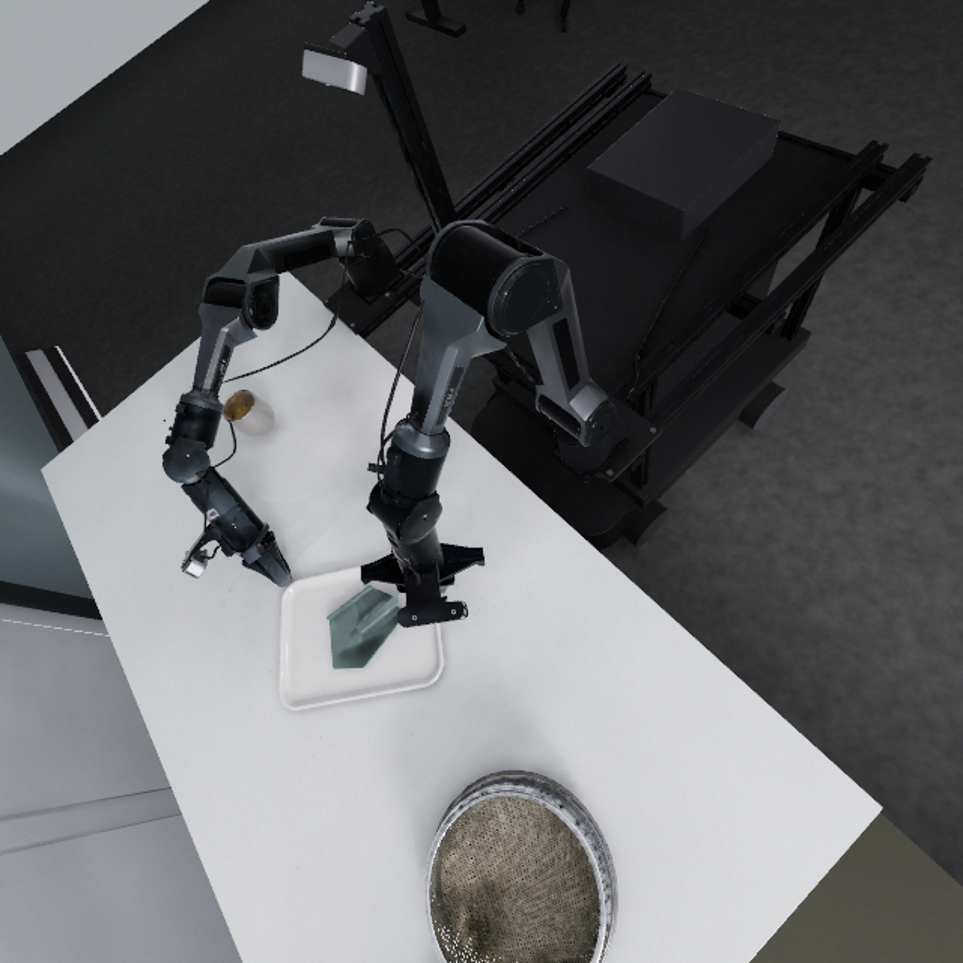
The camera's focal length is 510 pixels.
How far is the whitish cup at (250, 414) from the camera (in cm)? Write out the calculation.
Physical span ~ 9.5 cm
Edge pixels: (231, 395), (269, 433)
Span in the image = sqrt((269 - 231)**2 + (433 - 395)**2) = 54 px
Distance = focal length * physical span / span in the image = 510 * 9.5 / 54 = 89.7 cm
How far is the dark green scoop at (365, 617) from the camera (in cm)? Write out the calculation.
Physical span ~ 12.3 cm
Edge pixels: (332, 660), (384, 593)
Span in the image = sqrt((384 - 332)**2 + (660 - 593)**2) = 85 px
Distance = focal length * physical span / span in the image = 510 * 12.3 / 85 = 73.8 cm
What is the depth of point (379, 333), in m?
2.071
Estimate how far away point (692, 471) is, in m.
1.516
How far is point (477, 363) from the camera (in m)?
1.883
